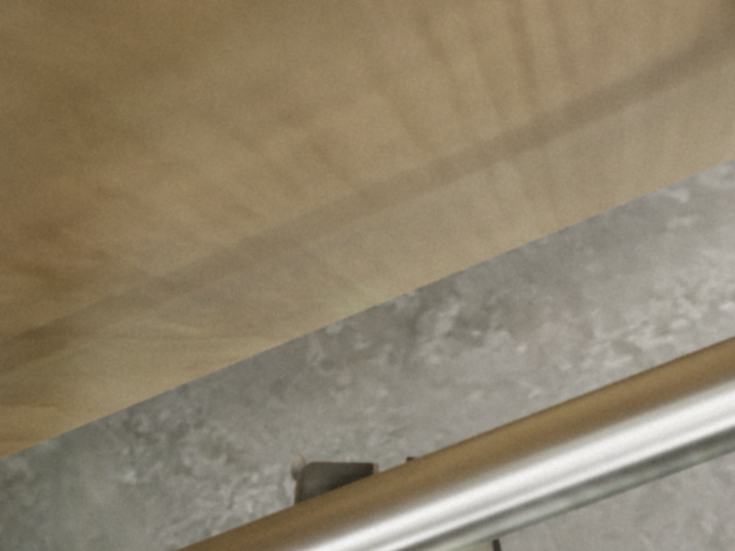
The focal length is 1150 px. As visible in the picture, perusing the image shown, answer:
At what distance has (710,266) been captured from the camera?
809 millimetres

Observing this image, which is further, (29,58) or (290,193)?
(290,193)

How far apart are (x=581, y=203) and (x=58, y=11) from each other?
0.099 m

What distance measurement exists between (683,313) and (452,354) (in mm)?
168

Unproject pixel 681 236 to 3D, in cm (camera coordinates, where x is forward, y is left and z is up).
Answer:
(81.6, -22.5, 2.8)

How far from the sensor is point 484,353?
84.0 centimetres

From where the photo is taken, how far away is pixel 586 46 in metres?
0.084

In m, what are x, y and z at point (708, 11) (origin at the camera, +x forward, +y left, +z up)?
(0.087, -0.026, 0.020)

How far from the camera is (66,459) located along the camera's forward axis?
91.0 centimetres

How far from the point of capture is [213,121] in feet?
0.237

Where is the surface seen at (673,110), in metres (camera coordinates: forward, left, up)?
(0.113, -0.030, 0.016)

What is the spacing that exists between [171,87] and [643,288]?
0.782 meters

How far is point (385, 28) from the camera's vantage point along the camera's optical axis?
6.8 cm

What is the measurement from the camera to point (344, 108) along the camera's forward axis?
0.257ft

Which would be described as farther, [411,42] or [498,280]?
[498,280]

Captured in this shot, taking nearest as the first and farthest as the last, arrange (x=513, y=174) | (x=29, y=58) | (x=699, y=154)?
(x=29, y=58), (x=513, y=174), (x=699, y=154)

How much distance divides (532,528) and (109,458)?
333 mm

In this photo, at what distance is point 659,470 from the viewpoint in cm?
7.7

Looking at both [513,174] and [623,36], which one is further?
[513,174]

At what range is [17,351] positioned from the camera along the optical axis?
0.112 metres

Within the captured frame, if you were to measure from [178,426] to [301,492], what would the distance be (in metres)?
0.810

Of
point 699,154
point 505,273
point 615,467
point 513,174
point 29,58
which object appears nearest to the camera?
point 29,58

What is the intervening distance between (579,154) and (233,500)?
78.8 cm
